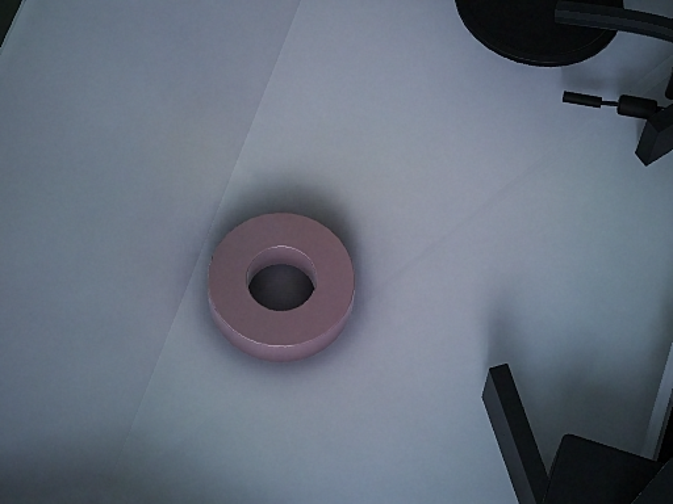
[request] depth from camera for point [201, 257]
Give it in centimeters.
[reply] 85.6 centimetres
[request] Is point [484, 482] less than 48 centimetres out from the lens?
[reply] no
[request] Checking: how far is point [557, 289] from my camera right now (centimeters)?
[reply] 85.5 centimetres
[request] Point [462, 255] — depth (centimeters)?
[reply] 86.0 centimetres
[request] What depth does the camera see point [8, 355] at (centimeters)?
[reply] 79.5 centimetres
[request] Estimate the true distance between point [201, 257] and point [254, 322]. Give it in centimeters.
[reply] 4.6 centimetres
